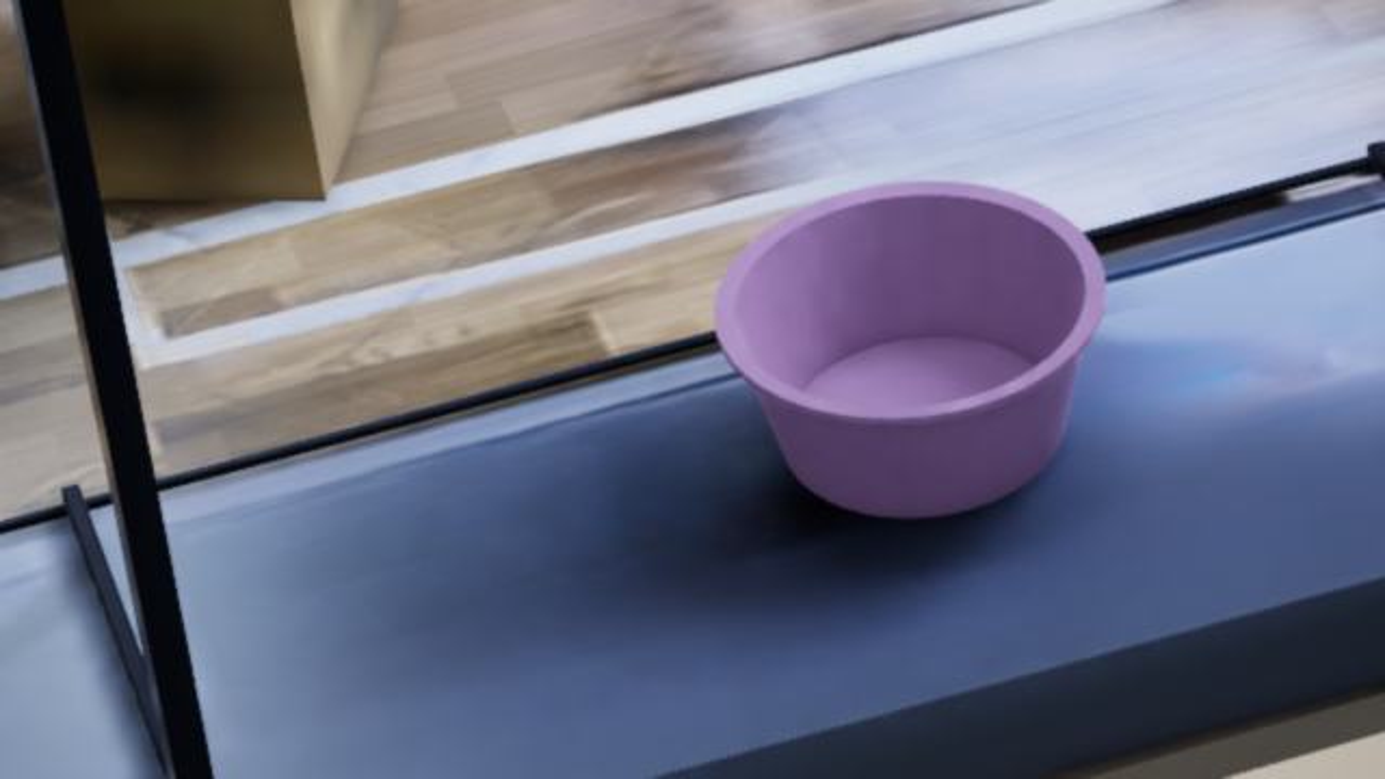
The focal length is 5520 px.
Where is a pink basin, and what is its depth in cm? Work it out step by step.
Position in the image: (849, 329)
Edges: (722, 349), (1084, 349)
Apparent size = 1084 − 722 = 362 px
Real size ≈ 28.6 cm
Depth = focal length × real size / apparent size = 5520 × 28.6 / 362 = 436.1 cm
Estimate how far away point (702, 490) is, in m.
4.425
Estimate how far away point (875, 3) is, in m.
5.154
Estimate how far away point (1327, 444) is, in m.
4.379
